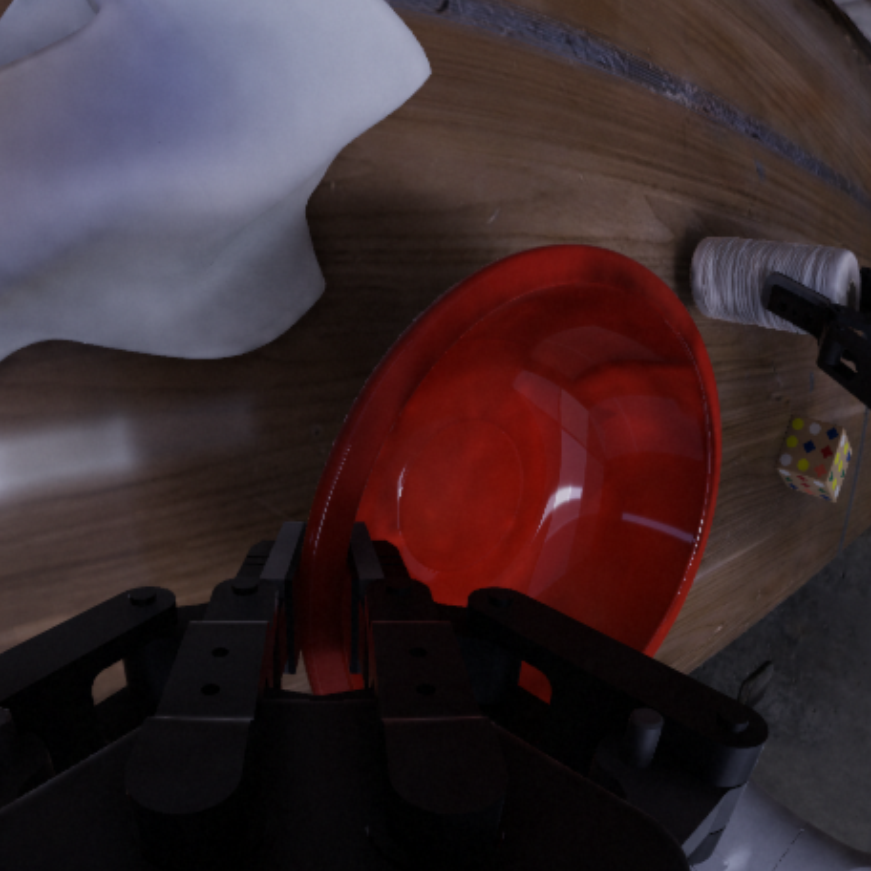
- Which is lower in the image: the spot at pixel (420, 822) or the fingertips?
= the spot at pixel (420, 822)
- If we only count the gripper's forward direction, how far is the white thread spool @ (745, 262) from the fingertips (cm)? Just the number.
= 16.3
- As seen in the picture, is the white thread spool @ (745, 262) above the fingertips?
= yes
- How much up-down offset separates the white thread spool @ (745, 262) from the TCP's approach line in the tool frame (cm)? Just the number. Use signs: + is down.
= -10.5
